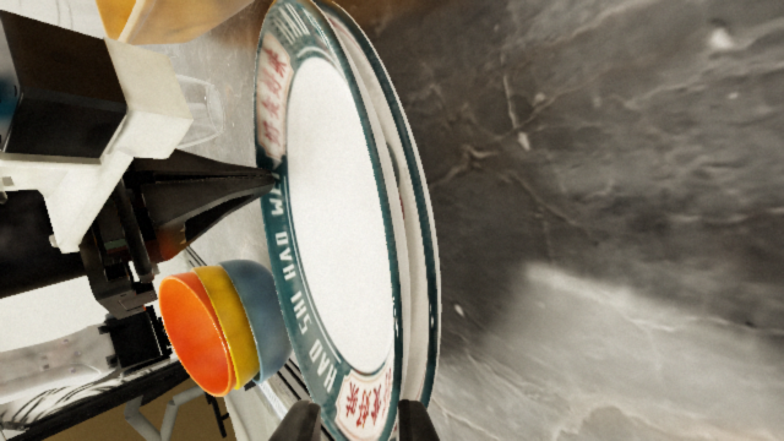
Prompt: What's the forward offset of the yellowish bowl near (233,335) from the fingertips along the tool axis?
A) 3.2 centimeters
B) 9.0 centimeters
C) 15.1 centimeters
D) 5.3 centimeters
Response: C

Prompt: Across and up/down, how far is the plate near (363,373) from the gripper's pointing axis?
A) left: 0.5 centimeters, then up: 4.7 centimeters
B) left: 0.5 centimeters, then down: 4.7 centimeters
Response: B

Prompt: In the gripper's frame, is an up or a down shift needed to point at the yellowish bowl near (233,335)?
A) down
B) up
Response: A

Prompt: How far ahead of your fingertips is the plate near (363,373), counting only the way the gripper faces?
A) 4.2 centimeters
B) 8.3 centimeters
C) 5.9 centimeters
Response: C

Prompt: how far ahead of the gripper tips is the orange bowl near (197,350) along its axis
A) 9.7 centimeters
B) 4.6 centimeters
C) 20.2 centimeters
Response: C

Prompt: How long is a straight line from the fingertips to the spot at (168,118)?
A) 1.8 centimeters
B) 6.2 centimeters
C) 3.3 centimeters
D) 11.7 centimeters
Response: D

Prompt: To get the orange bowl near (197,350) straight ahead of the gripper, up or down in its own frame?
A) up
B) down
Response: B

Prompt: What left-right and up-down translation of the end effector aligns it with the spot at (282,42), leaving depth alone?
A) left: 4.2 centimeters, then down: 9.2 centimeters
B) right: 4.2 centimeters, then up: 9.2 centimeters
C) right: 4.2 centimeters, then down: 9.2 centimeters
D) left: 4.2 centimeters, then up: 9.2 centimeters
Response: D

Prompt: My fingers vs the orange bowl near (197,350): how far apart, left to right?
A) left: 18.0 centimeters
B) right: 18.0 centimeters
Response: A

